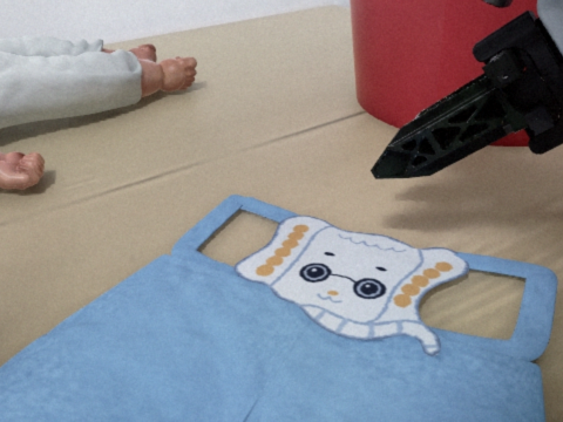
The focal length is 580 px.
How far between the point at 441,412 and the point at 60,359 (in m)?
0.163

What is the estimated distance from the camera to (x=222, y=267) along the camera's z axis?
317mm

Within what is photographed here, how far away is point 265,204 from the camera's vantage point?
0.378 metres

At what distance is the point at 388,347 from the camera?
0.258 m

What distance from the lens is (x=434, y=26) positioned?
0.430 metres

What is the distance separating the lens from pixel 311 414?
0.226 metres

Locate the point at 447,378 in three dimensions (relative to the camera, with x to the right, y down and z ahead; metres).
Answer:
(0.069, 0.070, 0.243)

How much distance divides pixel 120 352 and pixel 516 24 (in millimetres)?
233

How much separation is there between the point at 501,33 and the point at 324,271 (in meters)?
0.144

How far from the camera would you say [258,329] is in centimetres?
26.8

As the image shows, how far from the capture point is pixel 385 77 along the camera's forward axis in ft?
1.597

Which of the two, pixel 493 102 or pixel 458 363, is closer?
pixel 458 363

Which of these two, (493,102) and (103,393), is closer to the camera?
(103,393)

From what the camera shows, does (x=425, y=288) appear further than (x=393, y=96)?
No

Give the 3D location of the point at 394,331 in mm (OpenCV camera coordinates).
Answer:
(52, 55, 266)

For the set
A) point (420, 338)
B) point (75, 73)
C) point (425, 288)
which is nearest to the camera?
point (420, 338)

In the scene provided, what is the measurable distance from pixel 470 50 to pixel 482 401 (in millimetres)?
280

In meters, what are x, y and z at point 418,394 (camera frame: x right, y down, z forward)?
(0.055, 0.074, 0.235)

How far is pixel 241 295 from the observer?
0.290 meters

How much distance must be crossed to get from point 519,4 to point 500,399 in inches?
11.12

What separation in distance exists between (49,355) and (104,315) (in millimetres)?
33

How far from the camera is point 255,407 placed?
0.754 ft

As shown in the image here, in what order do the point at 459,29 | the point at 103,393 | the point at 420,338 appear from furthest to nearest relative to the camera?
the point at 459,29 → the point at 420,338 → the point at 103,393
